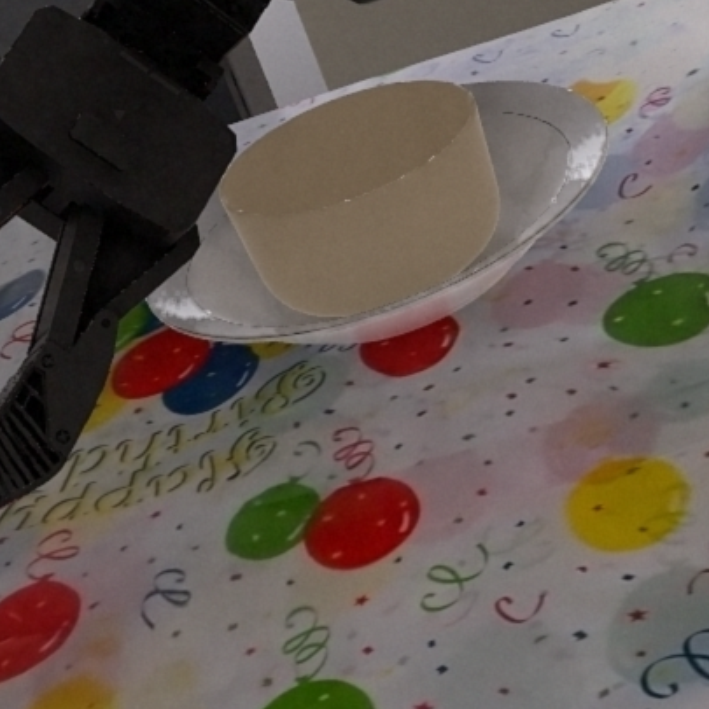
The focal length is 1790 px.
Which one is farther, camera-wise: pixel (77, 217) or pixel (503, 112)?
pixel (503, 112)

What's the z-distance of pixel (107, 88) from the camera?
roughly 58.6 cm

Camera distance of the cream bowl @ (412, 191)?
roughly 66.9 cm

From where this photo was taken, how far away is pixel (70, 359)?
roughly 57.3 cm

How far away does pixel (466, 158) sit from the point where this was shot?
roughly 68.4 cm

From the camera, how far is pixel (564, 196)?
roughly 67.6 cm

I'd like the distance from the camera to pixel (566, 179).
roughly 69.2 cm

